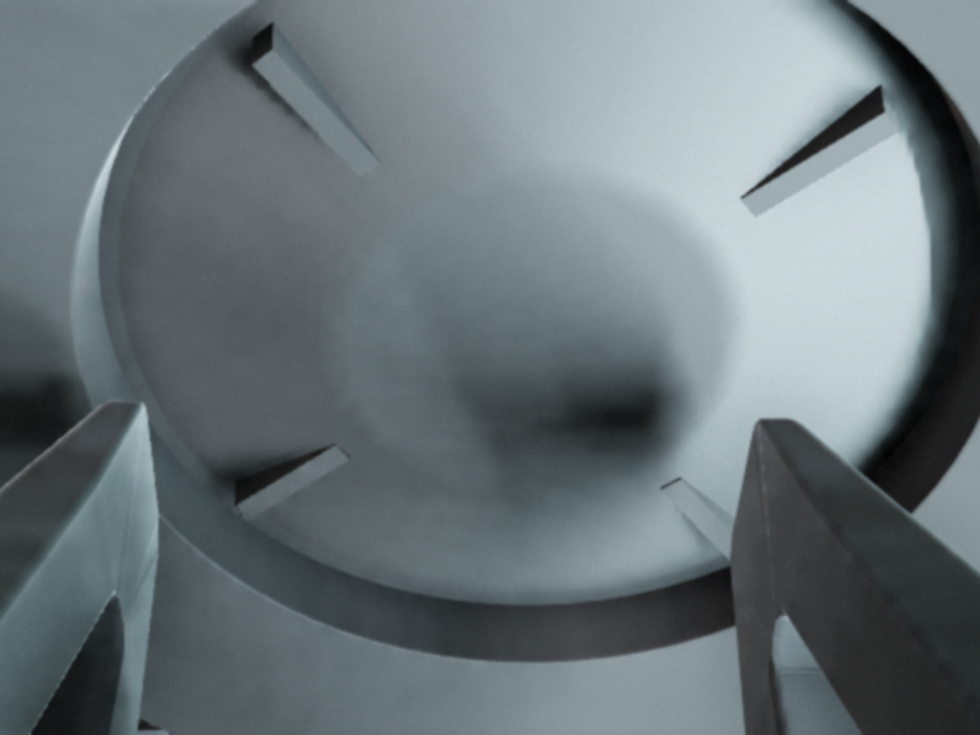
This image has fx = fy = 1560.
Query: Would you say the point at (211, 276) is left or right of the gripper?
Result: Left.
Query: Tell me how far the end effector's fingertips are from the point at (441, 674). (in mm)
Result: Around 31 millimeters, I'd say.
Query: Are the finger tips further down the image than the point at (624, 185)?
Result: Yep.
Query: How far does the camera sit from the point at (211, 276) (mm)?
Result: Looks like 122 millimeters.
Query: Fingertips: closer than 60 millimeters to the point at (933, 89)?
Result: yep
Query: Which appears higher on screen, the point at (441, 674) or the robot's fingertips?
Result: In the photo, the robot's fingertips appear higher than the point at (441, 674).
